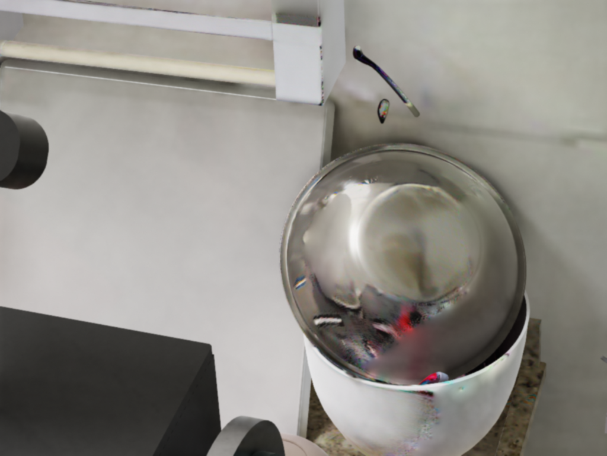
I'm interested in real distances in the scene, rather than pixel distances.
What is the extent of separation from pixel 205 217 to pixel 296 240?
0.144 metres

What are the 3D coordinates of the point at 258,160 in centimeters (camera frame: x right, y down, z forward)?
(-4.6, -6.8, 210.8)

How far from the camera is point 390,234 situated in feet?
6.477

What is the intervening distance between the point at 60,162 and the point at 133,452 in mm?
999

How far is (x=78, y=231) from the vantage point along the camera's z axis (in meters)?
2.176

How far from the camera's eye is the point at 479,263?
1.981 m

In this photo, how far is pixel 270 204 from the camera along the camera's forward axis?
6.932ft

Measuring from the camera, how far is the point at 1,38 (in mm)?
2084

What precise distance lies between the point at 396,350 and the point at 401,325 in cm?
3.2

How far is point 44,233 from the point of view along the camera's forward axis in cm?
218.5

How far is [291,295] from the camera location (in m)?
2.030

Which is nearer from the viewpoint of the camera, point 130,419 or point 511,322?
point 130,419

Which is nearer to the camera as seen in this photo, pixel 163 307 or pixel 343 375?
pixel 343 375

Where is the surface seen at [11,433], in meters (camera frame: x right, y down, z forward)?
(-0.170, 0.119, 1.217)

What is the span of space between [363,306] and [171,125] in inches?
12.01

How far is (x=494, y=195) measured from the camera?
2.082 meters
